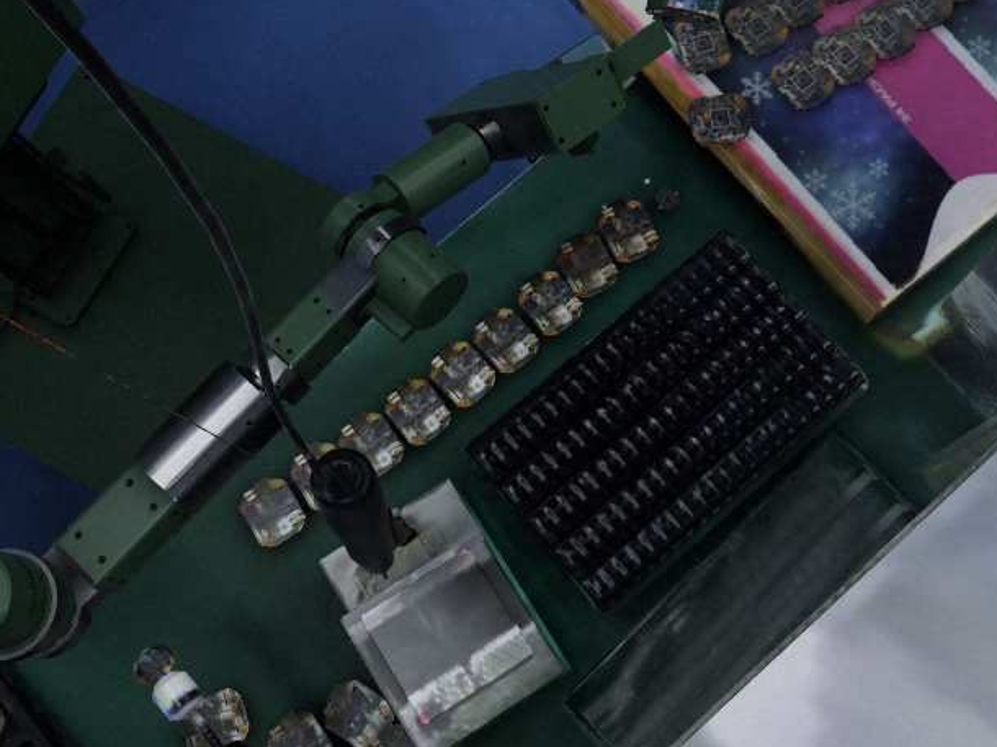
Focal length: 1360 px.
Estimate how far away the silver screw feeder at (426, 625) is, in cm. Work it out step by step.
Real size ≈ 13.5 cm
Edges: (364, 665), (511, 572)
Apparent size = √((511 − 364)² + (665 − 572)²) = 174 px
Depth = focal length × real size ÷ apparent size = 1360 × 13.5 ÷ 174 = 105.5 cm
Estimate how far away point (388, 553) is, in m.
1.00
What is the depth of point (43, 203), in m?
1.77
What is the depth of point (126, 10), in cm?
222.9
